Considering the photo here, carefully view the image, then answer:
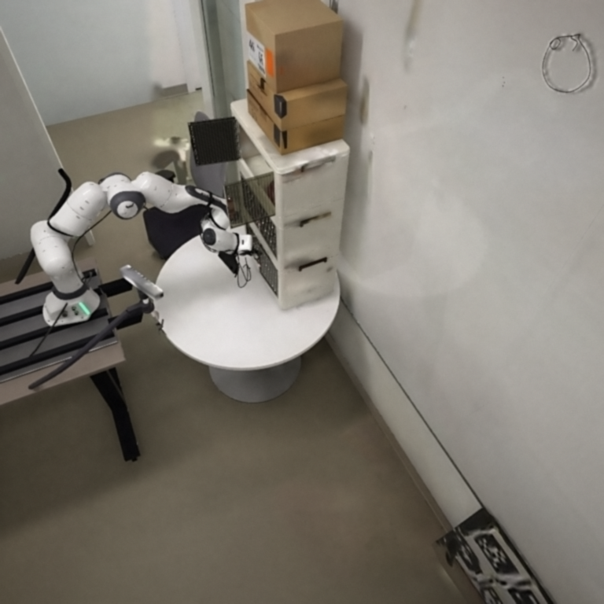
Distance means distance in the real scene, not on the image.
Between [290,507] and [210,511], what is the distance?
0.405m

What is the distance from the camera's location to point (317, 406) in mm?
2842

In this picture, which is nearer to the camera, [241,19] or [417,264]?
[417,264]

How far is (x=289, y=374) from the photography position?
294.2 centimetres

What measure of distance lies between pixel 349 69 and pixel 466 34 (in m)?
0.612

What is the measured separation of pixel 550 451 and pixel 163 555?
6.011 feet

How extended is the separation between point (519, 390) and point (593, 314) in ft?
1.403

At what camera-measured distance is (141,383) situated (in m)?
2.906

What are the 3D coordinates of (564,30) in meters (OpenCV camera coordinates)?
(0.525, -0.543, 0.982)

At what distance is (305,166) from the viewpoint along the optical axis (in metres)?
1.730

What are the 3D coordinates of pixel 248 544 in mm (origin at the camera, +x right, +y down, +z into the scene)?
(-262, 1181, 2391)

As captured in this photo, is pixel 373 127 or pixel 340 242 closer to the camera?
pixel 373 127

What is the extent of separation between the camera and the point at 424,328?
191.0cm

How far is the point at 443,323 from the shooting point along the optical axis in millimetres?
1774

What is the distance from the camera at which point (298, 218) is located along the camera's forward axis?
6.303ft

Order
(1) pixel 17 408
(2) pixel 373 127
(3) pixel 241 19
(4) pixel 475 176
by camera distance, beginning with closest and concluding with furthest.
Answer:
(4) pixel 475 176
(2) pixel 373 127
(3) pixel 241 19
(1) pixel 17 408

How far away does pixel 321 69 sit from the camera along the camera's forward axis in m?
1.627

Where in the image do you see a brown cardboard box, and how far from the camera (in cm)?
(289,27), 149.4 cm
